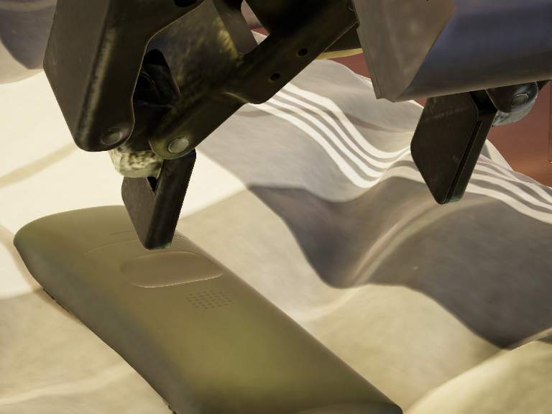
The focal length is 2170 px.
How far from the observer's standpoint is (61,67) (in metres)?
0.495

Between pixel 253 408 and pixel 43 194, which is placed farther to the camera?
pixel 43 194

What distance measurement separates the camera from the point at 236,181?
0.731 meters

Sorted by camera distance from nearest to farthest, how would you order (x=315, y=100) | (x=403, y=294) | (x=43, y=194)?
(x=403, y=294) → (x=43, y=194) → (x=315, y=100)

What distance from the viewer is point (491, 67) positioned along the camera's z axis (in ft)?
1.240

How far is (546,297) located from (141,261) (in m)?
0.123

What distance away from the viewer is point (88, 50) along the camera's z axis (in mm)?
478

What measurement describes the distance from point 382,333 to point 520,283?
4.6 cm

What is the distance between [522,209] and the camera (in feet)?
2.264

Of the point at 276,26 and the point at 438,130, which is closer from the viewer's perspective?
the point at 276,26

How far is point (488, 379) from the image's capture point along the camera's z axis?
0.580m

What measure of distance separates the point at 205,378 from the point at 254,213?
0.132 meters

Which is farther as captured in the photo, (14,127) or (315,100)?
(315,100)

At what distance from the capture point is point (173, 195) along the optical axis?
1.725 ft

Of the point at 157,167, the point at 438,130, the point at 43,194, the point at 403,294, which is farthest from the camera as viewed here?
the point at 43,194

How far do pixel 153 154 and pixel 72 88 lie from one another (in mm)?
34

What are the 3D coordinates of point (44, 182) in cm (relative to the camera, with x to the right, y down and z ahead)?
(-8.1, -0.9, 76.1)

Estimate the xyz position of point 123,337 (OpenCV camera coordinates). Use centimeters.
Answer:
(-4.4, 3.8, 63.0)

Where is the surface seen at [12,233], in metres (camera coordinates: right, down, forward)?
(-0.088, 0.009, 0.726)

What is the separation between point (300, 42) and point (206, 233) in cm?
22.0

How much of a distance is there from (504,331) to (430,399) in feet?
0.131

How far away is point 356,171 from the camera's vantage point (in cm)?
79.0

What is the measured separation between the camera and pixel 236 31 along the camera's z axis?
503mm
